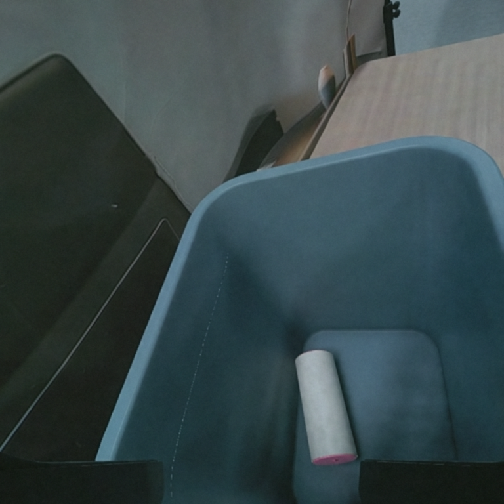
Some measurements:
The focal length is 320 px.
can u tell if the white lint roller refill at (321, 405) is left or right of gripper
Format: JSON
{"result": "right"}
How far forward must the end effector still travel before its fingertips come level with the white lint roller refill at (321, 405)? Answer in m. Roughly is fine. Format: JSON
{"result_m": 0.20}
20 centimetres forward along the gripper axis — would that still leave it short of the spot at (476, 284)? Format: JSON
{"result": false}
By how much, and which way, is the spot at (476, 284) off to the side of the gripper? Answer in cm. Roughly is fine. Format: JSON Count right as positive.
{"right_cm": 13}
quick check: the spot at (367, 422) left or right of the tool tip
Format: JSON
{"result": "right"}
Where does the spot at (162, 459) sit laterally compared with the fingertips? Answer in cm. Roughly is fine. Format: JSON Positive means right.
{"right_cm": -5}
